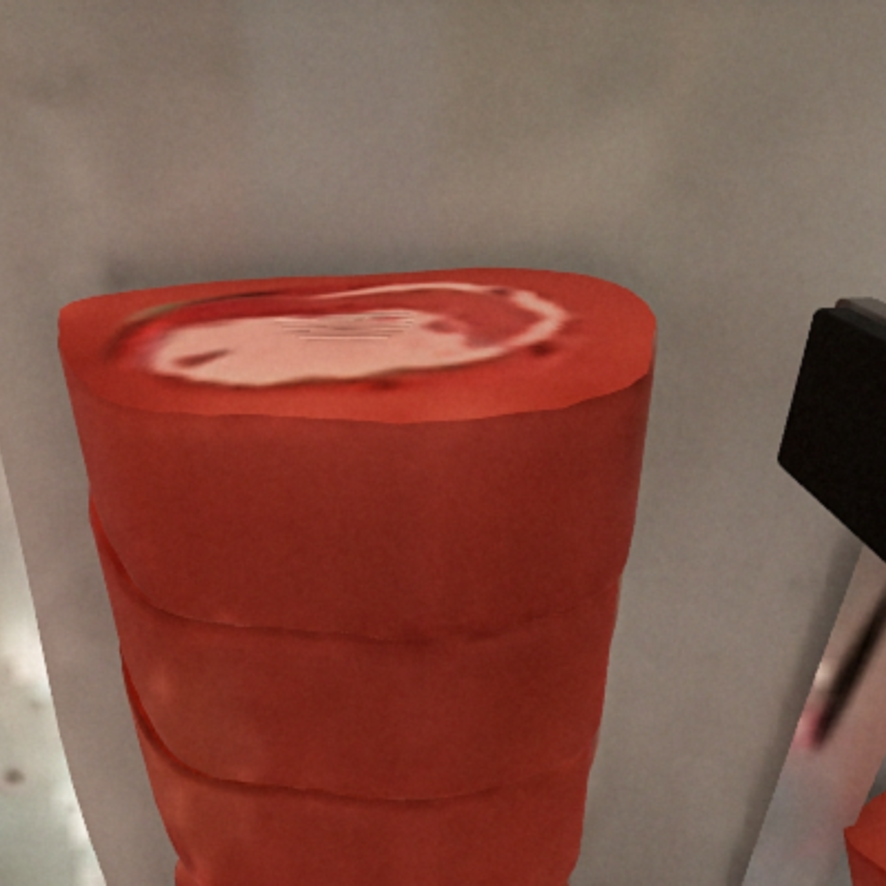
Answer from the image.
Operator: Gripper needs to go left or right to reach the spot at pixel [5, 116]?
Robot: left
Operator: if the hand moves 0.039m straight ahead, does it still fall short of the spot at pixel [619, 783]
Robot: yep
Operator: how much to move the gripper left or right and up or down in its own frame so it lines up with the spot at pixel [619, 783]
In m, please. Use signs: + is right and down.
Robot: (0.072, 0.148)
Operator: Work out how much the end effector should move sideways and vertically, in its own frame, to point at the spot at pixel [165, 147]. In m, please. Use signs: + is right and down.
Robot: (-0.034, -0.020)
